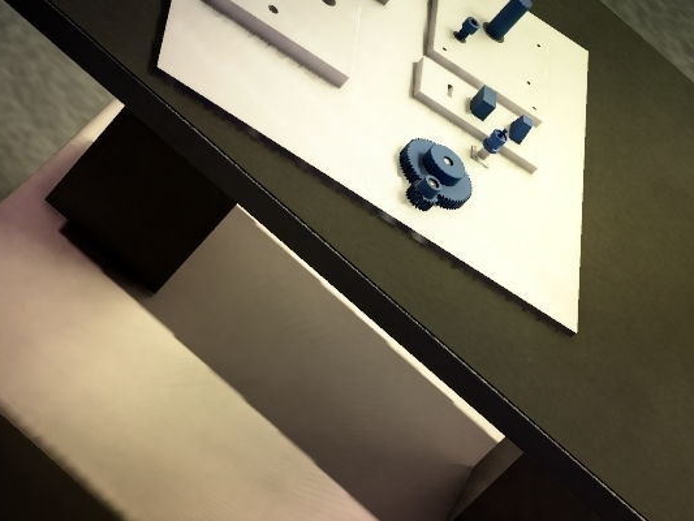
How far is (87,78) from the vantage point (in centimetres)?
395.0

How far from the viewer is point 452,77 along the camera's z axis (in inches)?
103.50

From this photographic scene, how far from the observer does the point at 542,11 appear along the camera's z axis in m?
2.83

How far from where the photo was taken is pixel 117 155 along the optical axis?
317.4cm

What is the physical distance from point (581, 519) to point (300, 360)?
328 millimetres

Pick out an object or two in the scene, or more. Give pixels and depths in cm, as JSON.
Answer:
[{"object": "blue peg", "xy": [499, 26], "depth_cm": 270.4}, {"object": "small blue block", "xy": [522, 129], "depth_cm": 262.0}]

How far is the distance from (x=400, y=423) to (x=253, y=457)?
234mm

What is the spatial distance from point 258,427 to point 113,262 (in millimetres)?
213

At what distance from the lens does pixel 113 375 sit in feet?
10.21

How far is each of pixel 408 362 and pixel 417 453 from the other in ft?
0.42

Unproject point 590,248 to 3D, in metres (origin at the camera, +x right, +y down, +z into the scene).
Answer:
(0.190, -0.010, 2.620)

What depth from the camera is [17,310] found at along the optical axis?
3.09 metres

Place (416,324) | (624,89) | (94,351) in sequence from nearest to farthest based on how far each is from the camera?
(416,324), (624,89), (94,351)

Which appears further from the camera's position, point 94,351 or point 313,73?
point 94,351

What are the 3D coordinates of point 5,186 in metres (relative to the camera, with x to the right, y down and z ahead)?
(-0.377, -0.081, 3.714)

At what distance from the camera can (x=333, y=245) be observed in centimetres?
240.0

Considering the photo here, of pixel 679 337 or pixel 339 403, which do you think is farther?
pixel 339 403

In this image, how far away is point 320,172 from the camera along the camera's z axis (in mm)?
2442
